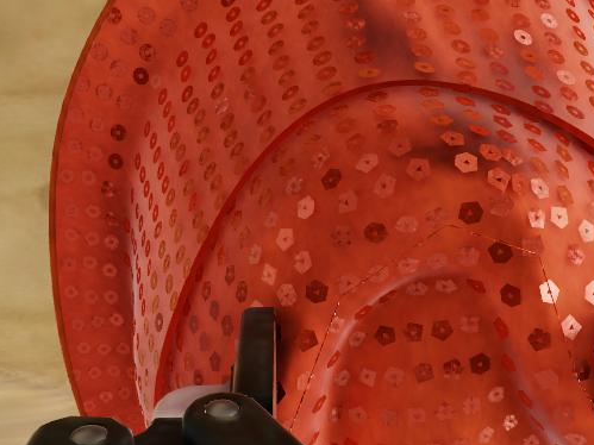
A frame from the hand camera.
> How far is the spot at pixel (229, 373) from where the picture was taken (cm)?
18
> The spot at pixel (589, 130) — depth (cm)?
18
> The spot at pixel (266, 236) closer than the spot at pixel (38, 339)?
yes
